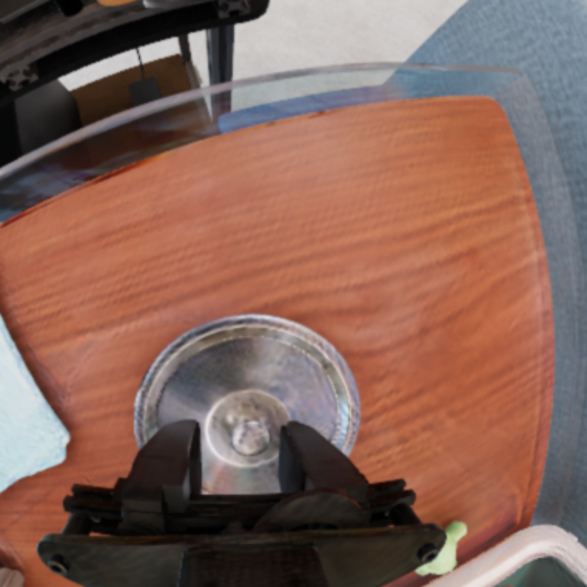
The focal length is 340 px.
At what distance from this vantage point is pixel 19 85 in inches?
5.42

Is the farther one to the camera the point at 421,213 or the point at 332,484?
the point at 421,213

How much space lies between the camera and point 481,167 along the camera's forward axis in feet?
0.512

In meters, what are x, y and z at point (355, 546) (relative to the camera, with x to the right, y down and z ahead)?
(0.017, 0.056, 0.062)

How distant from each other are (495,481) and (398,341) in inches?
5.26

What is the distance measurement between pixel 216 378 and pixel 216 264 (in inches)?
1.81

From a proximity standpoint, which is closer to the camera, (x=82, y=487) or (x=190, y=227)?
(x=82, y=487)

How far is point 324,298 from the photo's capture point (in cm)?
14.2

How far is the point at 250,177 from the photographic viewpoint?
0.133 metres

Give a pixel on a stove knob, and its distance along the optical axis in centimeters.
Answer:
[11, 583], 10.2 centimeters

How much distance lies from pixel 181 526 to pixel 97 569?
2.6cm

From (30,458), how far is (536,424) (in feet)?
0.961

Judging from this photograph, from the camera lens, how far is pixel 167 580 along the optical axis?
0.178 feet

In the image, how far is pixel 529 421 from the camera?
17.7cm

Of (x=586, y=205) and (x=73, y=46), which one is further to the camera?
(x=586, y=205)

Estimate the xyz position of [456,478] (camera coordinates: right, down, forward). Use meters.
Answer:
(0.101, 0.104, 0.167)

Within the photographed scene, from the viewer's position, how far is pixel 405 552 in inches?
2.59

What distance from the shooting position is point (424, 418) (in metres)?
0.157
